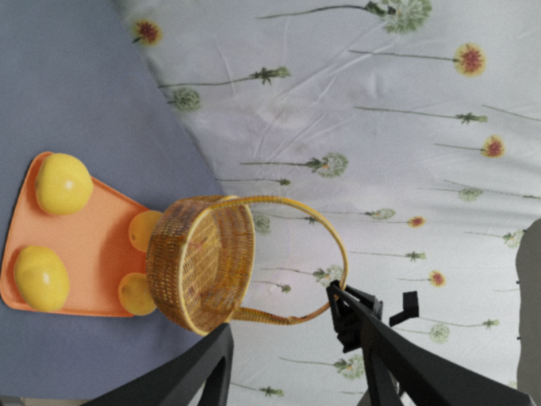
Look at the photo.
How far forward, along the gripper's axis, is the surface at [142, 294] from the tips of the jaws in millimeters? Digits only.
228
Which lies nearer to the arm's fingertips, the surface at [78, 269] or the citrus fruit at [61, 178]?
citrus fruit at [61, 178]
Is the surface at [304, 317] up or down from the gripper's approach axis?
down
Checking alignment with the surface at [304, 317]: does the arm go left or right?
right
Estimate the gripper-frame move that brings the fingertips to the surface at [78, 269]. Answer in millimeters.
left 337, then down 94, then forward 178
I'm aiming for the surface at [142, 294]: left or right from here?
left
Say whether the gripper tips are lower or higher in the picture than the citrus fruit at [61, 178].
lower
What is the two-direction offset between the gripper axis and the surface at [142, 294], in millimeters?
left 255, then down 164
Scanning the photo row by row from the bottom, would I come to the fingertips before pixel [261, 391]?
no
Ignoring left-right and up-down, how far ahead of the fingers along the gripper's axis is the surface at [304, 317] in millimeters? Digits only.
266
